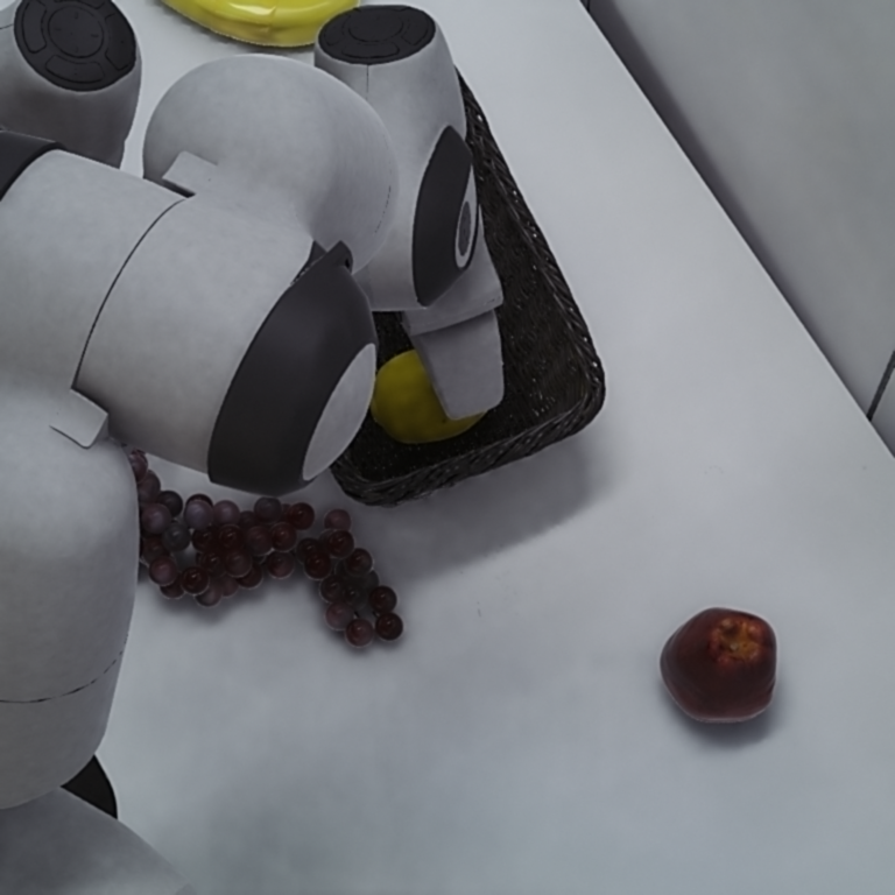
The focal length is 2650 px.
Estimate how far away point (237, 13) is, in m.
1.894
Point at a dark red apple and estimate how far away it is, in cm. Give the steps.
Position in the image: (695, 667)
Opposite edges: (718, 607), (718, 722)
Size in the image = 722 - 607 = 115 px
True size ≈ 7.6 cm
Depth = focal length × true size / size in the image = 2650 × 7.6 / 115 = 175.1 cm
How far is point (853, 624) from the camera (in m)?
1.767
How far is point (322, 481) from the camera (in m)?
1.801
